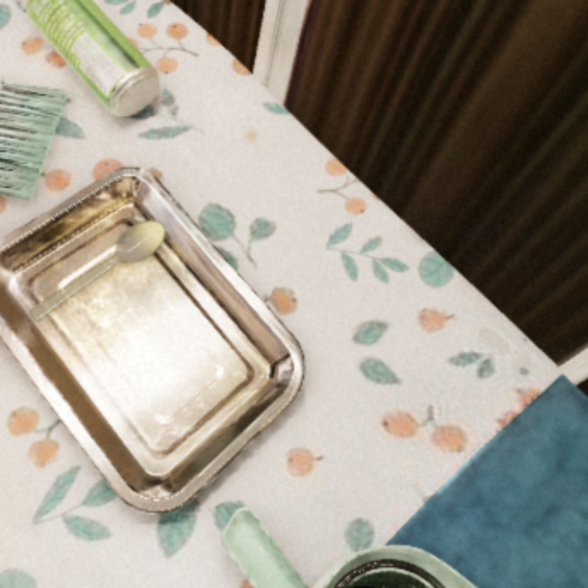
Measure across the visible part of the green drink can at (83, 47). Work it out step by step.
Real size ≈ 5.5 cm
Edge pixels: (67, 63), (111, 22)
Apparent size = √((111 − 67)² + (63 − 22)²) = 60 px
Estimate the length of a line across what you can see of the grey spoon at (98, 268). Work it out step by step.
Real size ≈ 13.0 cm
Edge pixels: (30, 314), (163, 225)
Apparent size = √((163 − 30)² + (314 − 225)²) = 160 px
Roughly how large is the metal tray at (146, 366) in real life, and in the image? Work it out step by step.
Real size ≈ 25.3 cm
Edge pixels: (49, 208), (235, 456)
Apparent size = √((235 − 49)² + (456 − 208)²) = 310 px
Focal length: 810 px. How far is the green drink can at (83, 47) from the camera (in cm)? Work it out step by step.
Distance = focal length × real size ÷ apparent size = 810 × 5.5 ÷ 60 = 74.2 cm
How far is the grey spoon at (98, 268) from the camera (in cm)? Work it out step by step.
Distance = focal length × real size ÷ apparent size = 810 × 13.0 ÷ 160 = 65.8 cm
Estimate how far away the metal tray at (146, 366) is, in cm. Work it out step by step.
Distance = focal length × real size ÷ apparent size = 810 × 25.3 ÷ 310 = 66.1 cm
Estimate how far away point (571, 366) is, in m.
1.128
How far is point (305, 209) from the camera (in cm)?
73.2
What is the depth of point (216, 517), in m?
0.599
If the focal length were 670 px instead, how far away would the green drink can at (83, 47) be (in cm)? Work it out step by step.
Distance = focal length × real size ÷ apparent size = 670 × 5.5 ÷ 60 = 61.4 cm
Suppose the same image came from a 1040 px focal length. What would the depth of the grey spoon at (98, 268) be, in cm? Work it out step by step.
Distance = focal length × real size ÷ apparent size = 1040 × 13.0 ÷ 160 = 84.5 cm
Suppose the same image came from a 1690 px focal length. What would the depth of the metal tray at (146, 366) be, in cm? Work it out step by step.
Distance = focal length × real size ÷ apparent size = 1690 × 25.3 ÷ 310 = 137.9 cm
